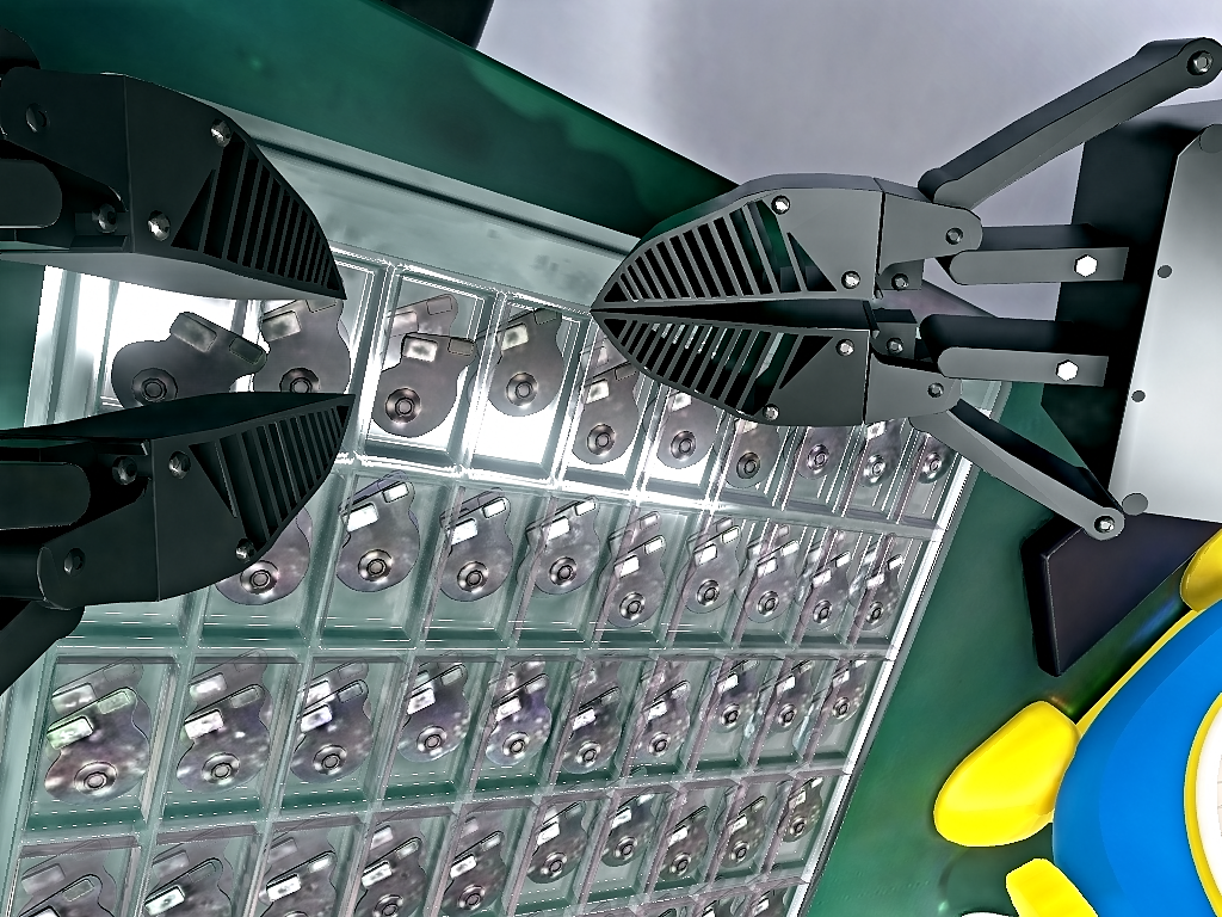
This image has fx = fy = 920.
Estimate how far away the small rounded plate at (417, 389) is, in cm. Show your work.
Actual size ≈ 2.6 cm
Edges: (396, 435), (442, 335)
Apparent size = √((442 − 396)² + (435 − 335)²) = 110 px
Depth = focal length × actual size ÷ apparent size = 920 × 2.6 ÷ 110 = 21.7 cm
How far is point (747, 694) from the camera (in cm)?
30.9
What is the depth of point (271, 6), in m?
0.18
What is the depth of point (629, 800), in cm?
29.7
